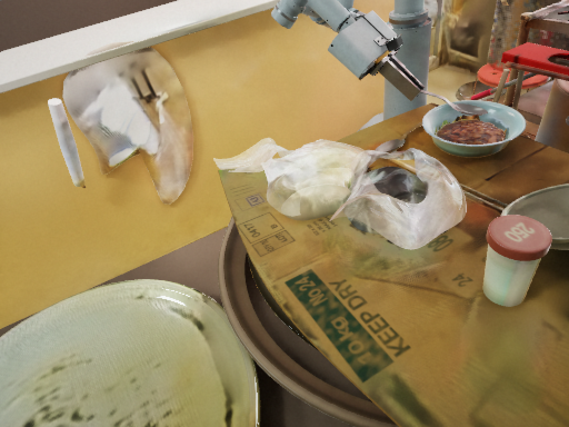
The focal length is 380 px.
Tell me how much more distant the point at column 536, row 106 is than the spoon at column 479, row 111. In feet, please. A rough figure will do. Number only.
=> 3
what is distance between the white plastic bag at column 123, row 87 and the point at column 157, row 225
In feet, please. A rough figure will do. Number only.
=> 2
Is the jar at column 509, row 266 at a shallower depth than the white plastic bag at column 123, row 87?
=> yes
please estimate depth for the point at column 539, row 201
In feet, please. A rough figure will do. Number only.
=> 2
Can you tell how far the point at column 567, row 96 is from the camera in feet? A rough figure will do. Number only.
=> 3
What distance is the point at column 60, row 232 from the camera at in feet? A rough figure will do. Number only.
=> 5
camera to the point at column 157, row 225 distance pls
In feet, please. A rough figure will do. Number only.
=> 6
